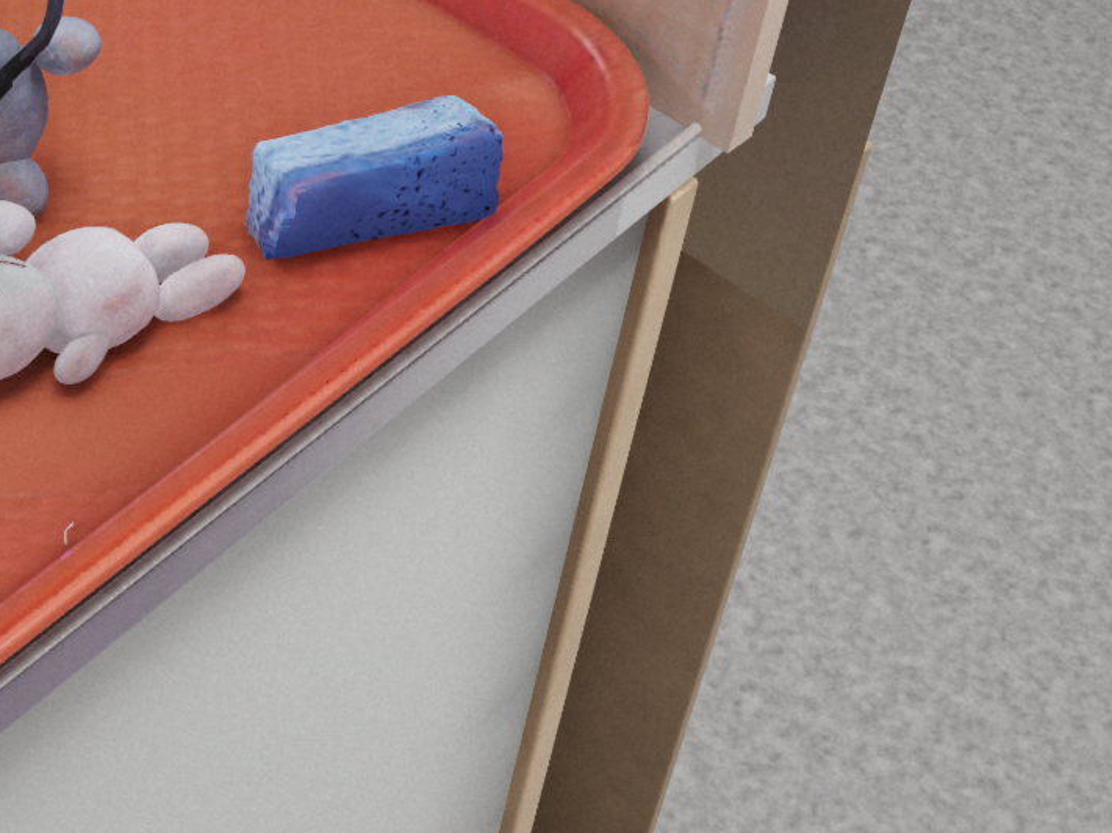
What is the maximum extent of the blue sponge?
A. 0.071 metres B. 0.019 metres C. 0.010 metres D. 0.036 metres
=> A. 0.071 metres
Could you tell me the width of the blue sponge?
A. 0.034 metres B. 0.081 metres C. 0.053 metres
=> A. 0.034 metres
